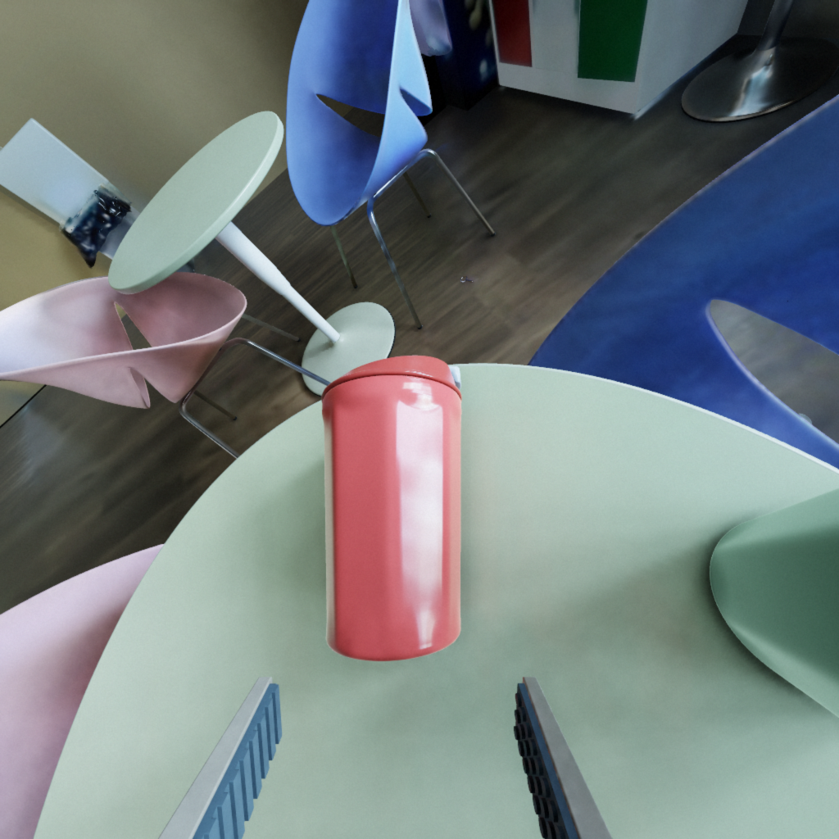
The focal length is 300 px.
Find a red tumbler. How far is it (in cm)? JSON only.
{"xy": [369, 553], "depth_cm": 13.1}
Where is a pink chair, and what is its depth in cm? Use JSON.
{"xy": [191, 341], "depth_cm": 74.5}
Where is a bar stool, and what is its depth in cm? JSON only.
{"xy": [793, 75], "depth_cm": 93.3}
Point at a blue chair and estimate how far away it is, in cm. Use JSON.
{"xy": [380, 65], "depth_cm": 93.3}
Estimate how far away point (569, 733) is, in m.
0.135
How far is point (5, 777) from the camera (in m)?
0.362
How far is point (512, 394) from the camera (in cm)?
20.8
